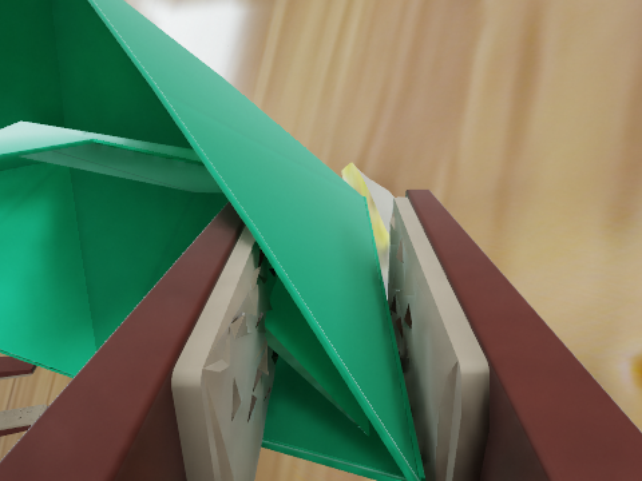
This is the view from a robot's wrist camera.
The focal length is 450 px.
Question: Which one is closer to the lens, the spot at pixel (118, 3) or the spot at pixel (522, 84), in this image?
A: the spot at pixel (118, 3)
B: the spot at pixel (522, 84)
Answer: A

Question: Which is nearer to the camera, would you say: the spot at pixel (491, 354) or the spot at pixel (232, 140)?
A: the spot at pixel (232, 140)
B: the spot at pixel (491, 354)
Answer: B

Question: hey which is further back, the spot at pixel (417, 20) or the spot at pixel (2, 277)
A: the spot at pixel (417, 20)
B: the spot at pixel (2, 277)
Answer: A

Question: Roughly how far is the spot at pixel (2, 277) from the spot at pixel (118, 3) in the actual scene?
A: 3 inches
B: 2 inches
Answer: A

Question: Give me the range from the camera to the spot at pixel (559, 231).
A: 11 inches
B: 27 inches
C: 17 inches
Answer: A

